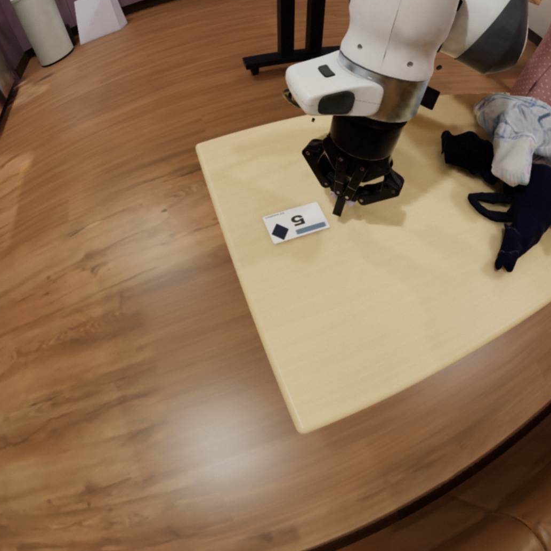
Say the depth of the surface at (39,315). 35.3 inches
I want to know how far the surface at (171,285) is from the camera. 36.5 inches
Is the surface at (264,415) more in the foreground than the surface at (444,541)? no
